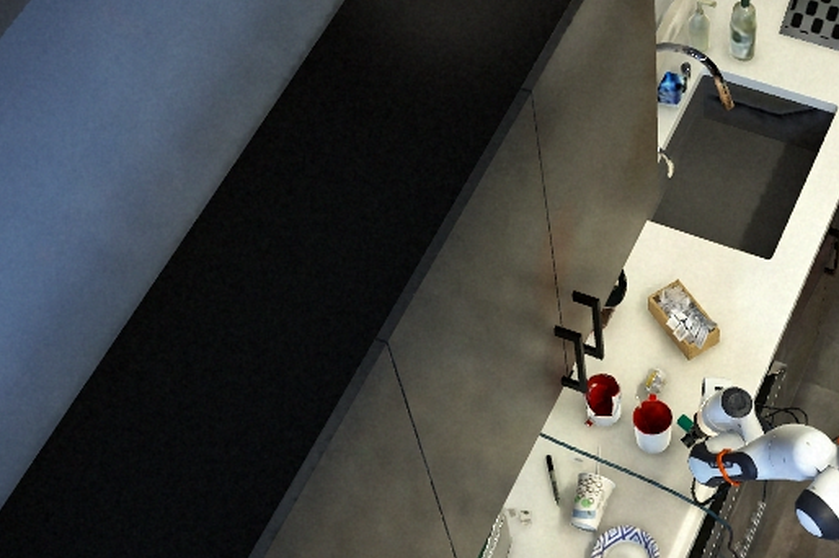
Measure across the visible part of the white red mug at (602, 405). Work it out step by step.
Real size: about 12.3 cm
Edges: (601, 373), (604, 425)
Size in pixels = sqrt((604 - 601)^2 + (425 - 373)^2) = 52 px
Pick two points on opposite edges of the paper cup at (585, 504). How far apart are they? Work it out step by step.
Real size: about 13.1 cm
Edges: (576, 528), (598, 475)
Size in pixels = sqrt((598 - 576)^2 + (528 - 475)^2) = 57 px
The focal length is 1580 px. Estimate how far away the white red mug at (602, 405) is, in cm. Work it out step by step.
Depth = focal length * real size / size in pixels = 1580 * 12.3 / 52 = 373.7 cm
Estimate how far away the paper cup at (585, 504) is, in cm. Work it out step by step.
Depth = focal length * real size / size in pixels = 1580 * 13.1 / 57 = 363.1 cm
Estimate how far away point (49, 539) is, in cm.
201.2
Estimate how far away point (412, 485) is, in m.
2.44
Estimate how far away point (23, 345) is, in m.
1.98
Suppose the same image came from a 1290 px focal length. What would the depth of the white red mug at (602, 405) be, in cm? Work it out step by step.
Depth = focal length * real size / size in pixels = 1290 * 12.3 / 52 = 305.1 cm
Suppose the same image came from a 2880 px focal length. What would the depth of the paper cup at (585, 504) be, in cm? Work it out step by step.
Depth = focal length * real size / size in pixels = 2880 * 13.1 / 57 = 661.9 cm
